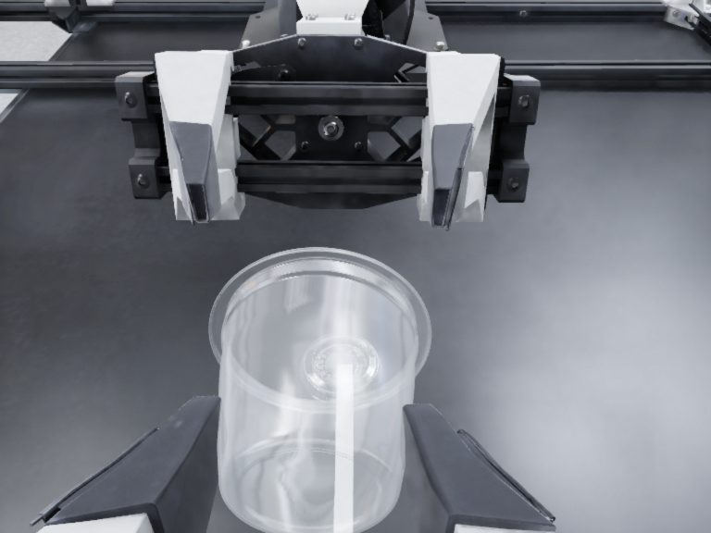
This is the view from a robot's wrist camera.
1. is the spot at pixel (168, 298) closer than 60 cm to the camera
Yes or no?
Yes.
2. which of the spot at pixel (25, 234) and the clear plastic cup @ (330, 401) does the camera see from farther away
The spot at pixel (25, 234).
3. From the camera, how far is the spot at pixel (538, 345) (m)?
About 0.336 m.
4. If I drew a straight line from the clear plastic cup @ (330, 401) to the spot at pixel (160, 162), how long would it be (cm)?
About 16.3 cm.
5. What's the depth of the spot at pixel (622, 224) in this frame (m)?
About 0.417 m.
